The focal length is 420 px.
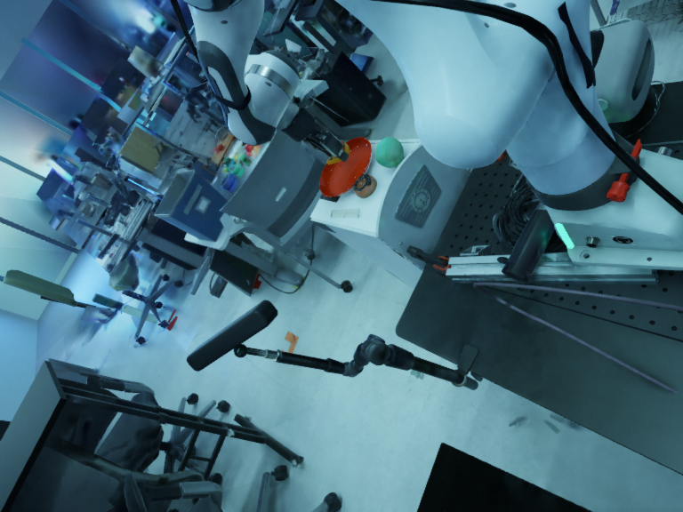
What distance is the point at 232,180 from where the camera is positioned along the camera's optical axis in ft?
7.54

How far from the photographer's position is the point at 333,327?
84.72 inches

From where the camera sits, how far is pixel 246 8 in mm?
590

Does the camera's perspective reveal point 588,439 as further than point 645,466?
Yes

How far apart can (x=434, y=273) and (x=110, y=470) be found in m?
1.36

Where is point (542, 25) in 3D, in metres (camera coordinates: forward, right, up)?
(0.336, 0.160, 0.184)

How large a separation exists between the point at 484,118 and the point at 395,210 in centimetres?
52.4

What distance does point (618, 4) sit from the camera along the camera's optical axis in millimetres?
1577

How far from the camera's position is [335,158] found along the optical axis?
106.8 centimetres

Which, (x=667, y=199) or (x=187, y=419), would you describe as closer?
(x=667, y=199)

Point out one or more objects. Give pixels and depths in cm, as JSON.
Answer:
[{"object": "brown round donut toy", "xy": [368, 181], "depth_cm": 99.5}, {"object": "dark cylinder", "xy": [529, 253], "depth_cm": 68.0}, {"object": "mint green ball", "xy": [384, 154], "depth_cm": 94.8}]

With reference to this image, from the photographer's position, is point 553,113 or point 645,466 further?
point 645,466

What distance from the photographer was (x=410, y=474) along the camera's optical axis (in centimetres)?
151.5

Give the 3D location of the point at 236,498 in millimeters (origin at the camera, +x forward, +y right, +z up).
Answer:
(2098, -524, -1206)

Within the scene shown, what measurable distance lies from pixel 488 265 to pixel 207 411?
7.049 feet

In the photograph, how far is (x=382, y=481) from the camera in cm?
157.9

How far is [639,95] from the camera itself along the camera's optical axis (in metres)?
0.67

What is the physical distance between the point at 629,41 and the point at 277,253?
2412mm
